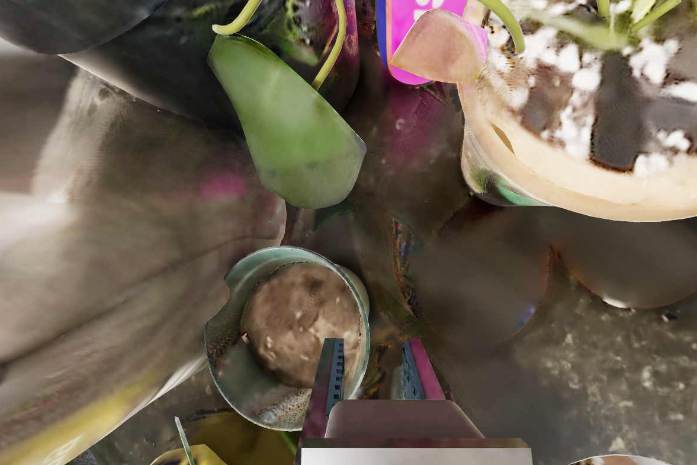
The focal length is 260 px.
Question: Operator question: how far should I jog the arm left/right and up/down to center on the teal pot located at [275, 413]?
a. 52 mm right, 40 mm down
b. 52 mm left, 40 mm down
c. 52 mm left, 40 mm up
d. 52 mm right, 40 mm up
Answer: b

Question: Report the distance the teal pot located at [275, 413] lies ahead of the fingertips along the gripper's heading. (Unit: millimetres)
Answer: 8 mm.

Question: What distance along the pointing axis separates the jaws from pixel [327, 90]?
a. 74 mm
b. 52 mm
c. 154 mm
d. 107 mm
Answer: d

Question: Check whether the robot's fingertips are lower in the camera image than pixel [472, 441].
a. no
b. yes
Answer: a

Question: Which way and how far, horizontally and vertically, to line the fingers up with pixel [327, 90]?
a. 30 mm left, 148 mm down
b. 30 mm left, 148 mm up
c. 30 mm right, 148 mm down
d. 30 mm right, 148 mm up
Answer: b

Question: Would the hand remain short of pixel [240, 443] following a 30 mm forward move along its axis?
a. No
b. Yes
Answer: b

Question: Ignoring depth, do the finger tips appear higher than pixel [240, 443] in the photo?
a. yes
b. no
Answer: a

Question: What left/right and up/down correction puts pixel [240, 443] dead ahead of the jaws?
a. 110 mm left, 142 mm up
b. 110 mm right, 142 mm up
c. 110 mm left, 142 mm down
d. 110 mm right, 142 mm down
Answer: c

